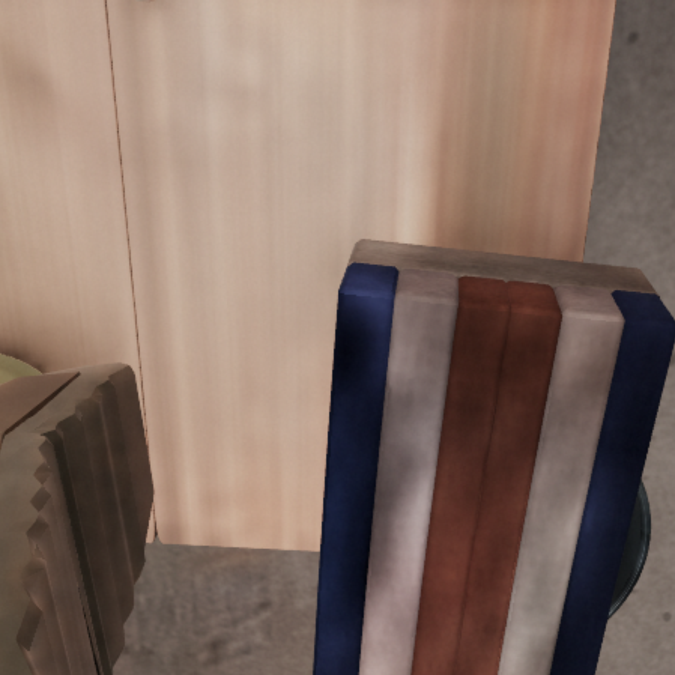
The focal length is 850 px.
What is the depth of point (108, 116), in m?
0.26
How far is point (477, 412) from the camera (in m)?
0.15
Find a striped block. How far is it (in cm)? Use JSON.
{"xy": [432, 490], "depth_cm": 15.4}
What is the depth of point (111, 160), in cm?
26.7
